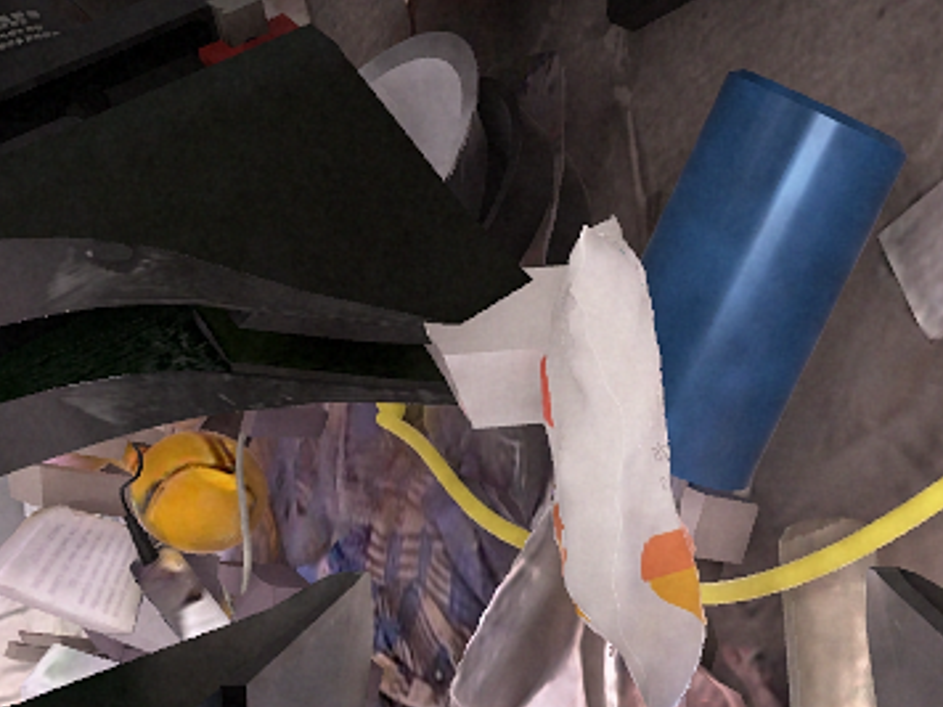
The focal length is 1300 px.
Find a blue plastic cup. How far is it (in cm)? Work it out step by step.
Pixel: (735, 205)
Opposite edges: (649, 241), (826, 326)
Span in the image = √((826 - 649)² + (326 - 241)²) = 196 px
True span ≈ 6.4 cm
Distance from the camera = focal length × true span / span in the image = 1300 × 6.4 / 196 = 42.4 cm
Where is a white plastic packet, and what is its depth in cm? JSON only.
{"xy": [621, 533], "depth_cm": 22.6}
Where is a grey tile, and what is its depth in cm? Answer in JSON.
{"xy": [941, 282], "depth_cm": 40.3}
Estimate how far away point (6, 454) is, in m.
0.265
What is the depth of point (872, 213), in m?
0.409
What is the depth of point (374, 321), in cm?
24.4
